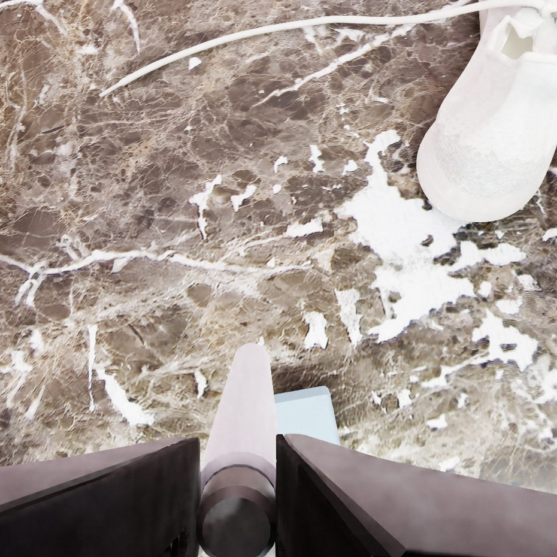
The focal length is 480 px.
(1) Determine the lateral and vertical displacement of the end effector required to align it with the white shoe lace at (502, 3) in the end effector's frame.
[a] 5.4 inches right and 6.5 inches down [b] 5.4 inches left and 6.5 inches up [c] 5.4 inches left and 6.5 inches down [d] 5.4 inches right and 6.5 inches up
Solution: [d] 5.4 inches right and 6.5 inches up
(2) Measured only along the gripper's pointing direction, how far away from the fingertips is the white shoe lace at (502, 3)?
[a] 4.1 inches [b] 6.0 inches [c] 9.0 inches
Solution: [c] 9.0 inches
